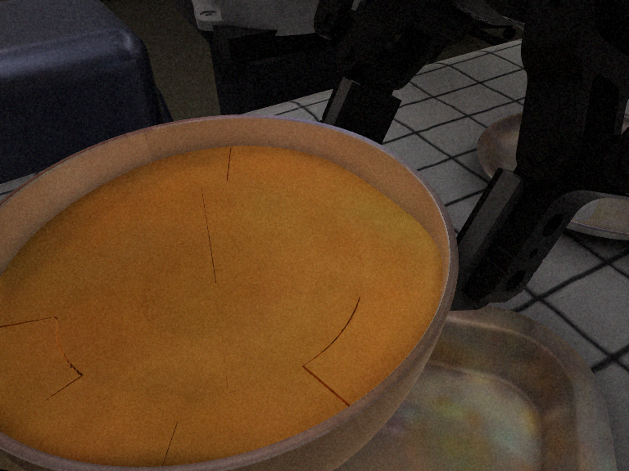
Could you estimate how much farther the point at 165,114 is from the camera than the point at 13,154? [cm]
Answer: approximately 12.9 centimetres
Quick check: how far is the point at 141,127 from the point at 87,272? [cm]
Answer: approximately 40.7 centimetres
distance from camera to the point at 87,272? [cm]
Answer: approximately 13.6 centimetres
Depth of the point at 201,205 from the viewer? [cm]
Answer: approximately 15.2 centimetres
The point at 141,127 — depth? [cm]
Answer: approximately 51.0 centimetres
